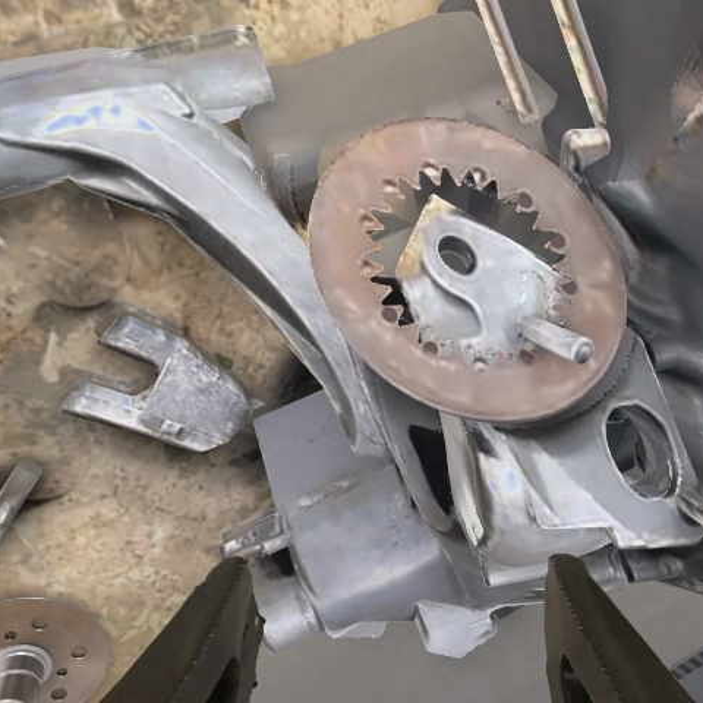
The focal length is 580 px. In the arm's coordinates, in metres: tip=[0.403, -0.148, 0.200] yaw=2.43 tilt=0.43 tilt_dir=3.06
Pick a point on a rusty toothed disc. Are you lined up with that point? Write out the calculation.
Rusty toothed disc: at (347, 246)
Going straight down, the gripper lands at: (248, 297)
Error right in the picture ≈ 0.023 m
Error up in the picture ≈ 0.041 m
Picture right, in the arm's axes = (cos(yaw), sin(yaw)) = (cos(2.43), sin(2.43)) = (-0.757, 0.653)
Picture up, in the arm's axes = (-sin(yaw), cos(yaw)) = (-0.653, -0.757)
Move = error right × picture right + error up × picture up = 0.023 × (-0.757, 0.653) + 0.041 × (-0.653, -0.757) = (-0.044, -0.016) m
New position = tip + move = (0.403, -0.148) + (-0.044, -0.016) = (0.359, -0.164) m
Distance to move = √((-0.044)² + (-0.016)²) = 0.047 m
Lined up (within 0.02 m)? 0.047 ≥ 0.02, so no
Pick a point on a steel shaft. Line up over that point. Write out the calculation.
Steel shaft: at (6, 497)
Going straight down, the gripper lands at: (248, 297)
Error right in the picture ≈ -0.145 m
Error up in the picture ≈ -0.115 m
Picture right, in the arm's axes = (cos(yaw), sin(yaw)) = (cos(2.43), sin(2.43)) = (-0.757, 0.653)
Picture up, in the arm's axes = (-sin(yaw), cos(yaw)) = (-0.653, -0.757)
Move = error right × picture right + error up × picture up = -0.145 × (-0.757, 0.653) + (-0.115) × (-0.653, -0.757) = (0.185, -0.008) m
New position = tip + move = (0.403, -0.148) + (0.185, -0.008) = (0.588, -0.156) m
Distance to move = √(0.185² + (-0.008)²) = 0.185 m
Lined up before moving (within 0.02 m)? 0.185 ≥ 0.02, so no
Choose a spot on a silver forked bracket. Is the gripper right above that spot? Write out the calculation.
Silver forked bracket: at (210, 412)
Going straight down, the gripper lands at: (248, 297)
Error right in the picture ≈ -0.027 m
Error up in the picture ≈ -0.079 m
Picture right, in the arm's axes = (cos(yaw), sin(yaw)) = (cos(2.43), sin(2.43)) = (-0.757, 0.653)
Picture up, in the arm's axes = (-sin(yaw), cos(yaw)) = (-0.653, -0.757)
Move = error right × picture right + error up × picture up = -0.027 × (-0.757, 0.653) + (-0.079) × (-0.653, -0.757) = (0.072, 0.042) m
New position = tip + move = (0.403, -0.148) + (0.072, 0.042) = (0.475, -0.106) m
Distance to move = √(0.072² + 0.042²) = 0.083 m
Lined up (within 0.02 m)? 0.083 ≥ 0.02, so no
